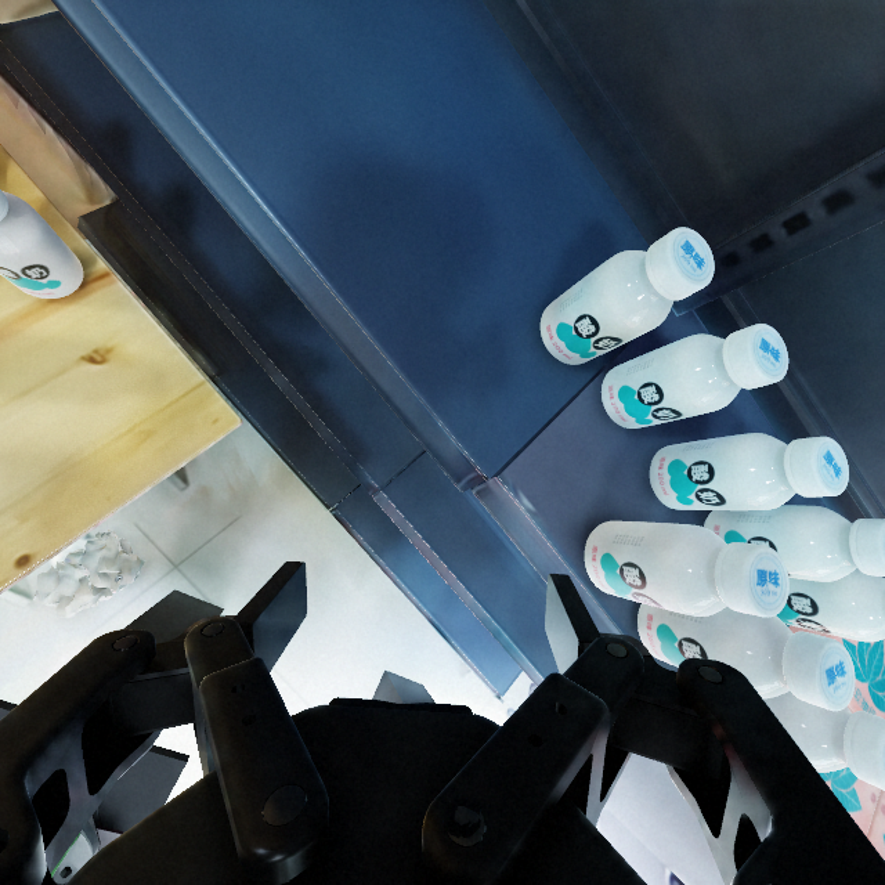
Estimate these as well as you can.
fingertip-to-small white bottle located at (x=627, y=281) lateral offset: 11.9 cm right
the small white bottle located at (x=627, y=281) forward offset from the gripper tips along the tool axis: 13.8 cm
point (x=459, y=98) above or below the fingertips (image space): above
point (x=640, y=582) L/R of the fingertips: right
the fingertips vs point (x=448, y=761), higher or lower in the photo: higher
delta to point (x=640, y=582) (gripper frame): 13.5 cm right, then 6.4 cm down, then 11.4 cm forward
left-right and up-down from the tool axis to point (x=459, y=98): 0.8 cm right, then 31.2 cm up
